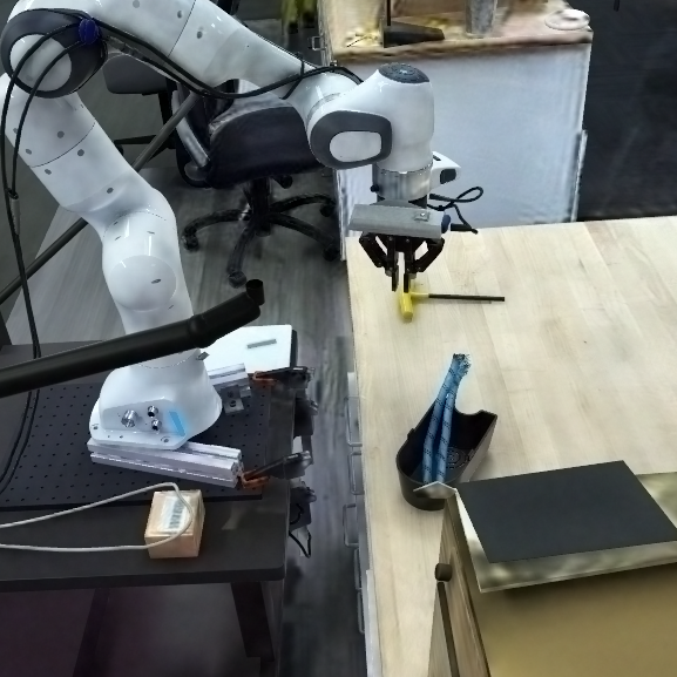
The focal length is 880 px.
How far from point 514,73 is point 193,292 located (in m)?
1.353

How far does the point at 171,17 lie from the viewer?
1.060 m

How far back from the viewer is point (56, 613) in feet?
6.202

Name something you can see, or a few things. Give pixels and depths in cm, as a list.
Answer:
- blue rope (448, 408): 127.8 cm
- small carton (162, 512): 135.0 cm

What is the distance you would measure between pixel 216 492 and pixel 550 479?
749mm

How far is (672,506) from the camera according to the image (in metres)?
0.761

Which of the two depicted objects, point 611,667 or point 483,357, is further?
point 483,357

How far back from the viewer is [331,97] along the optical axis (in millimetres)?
1203

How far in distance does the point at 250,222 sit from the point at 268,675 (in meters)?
1.848

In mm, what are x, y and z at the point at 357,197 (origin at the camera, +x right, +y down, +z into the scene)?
(65, -487, 3038)

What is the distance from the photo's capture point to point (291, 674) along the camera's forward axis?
1974 mm

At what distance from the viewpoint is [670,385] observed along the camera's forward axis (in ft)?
4.569

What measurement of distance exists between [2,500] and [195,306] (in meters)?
1.741

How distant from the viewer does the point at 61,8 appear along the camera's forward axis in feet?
3.361

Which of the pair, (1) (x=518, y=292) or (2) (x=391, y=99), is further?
(1) (x=518, y=292)

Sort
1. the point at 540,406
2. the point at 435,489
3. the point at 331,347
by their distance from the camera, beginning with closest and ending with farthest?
the point at 435,489
the point at 540,406
the point at 331,347

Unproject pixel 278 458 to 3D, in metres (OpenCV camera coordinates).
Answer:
(-0.102, 0.204, 1.499)

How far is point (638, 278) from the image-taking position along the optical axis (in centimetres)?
163.3
